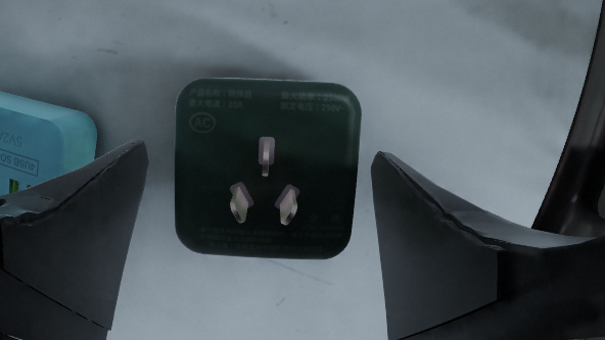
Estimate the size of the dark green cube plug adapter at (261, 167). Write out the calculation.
True span ≈ 5.6 cm
Edge pixels: (174, 164), (357, 172)
Apparent span = √((357 - 174)² + (172 - 164)²) = 183 px
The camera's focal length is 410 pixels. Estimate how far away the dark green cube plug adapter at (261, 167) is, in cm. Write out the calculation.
Depth = focal length × true span / apparent span = 410 × 5.6 / 183 = 12.5 cm
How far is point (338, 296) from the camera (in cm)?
18.5
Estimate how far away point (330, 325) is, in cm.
18.7
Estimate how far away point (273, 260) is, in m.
0.184
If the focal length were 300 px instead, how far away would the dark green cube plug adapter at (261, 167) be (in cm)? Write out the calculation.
Depth = focal length × true span / apparent span = 300 × 5.6 / 183 = 9.2 cm
